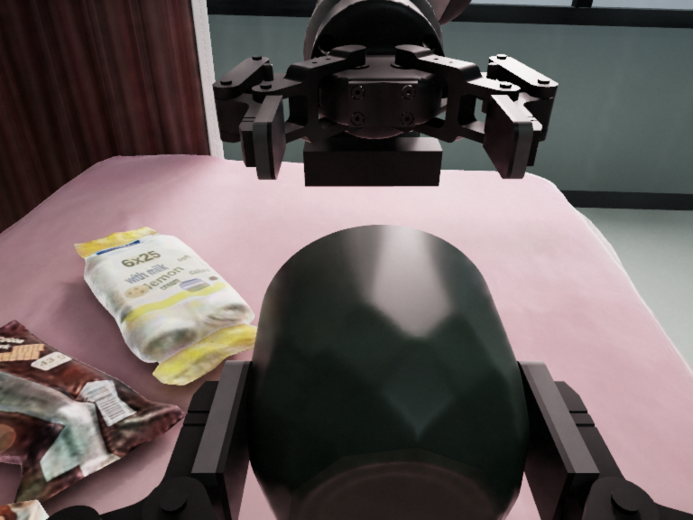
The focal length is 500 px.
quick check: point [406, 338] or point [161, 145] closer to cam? Between point [406, 338] and point [161, 145], the one closer to the camera is point [406, 338].
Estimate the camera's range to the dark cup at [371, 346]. The dark cup at [371, 346] sits 4.2 inches from the camera.
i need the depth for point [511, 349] In this image, the depth of point [511, 349] is roughly 5.0 inches.
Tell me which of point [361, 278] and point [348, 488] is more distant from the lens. Of the two, point [361, 278] and point [348, 488], the farther is point [361, 278].
